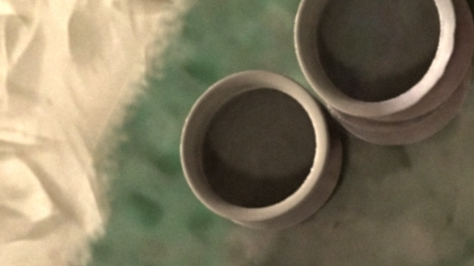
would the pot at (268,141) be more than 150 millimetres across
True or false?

true

